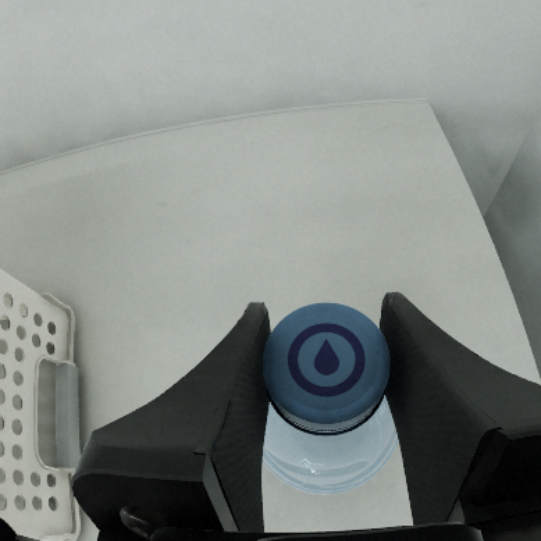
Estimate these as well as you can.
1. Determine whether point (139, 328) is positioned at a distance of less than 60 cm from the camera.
yes
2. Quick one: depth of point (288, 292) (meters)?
Approximately 0.291 m.
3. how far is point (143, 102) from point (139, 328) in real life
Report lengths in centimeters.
Best guess: 20.3 cm.
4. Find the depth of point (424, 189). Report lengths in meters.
0.322 m, roughly.
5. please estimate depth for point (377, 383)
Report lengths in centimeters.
Point (377, 383) sits about 9.1 cm away.
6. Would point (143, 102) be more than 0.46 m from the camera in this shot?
no
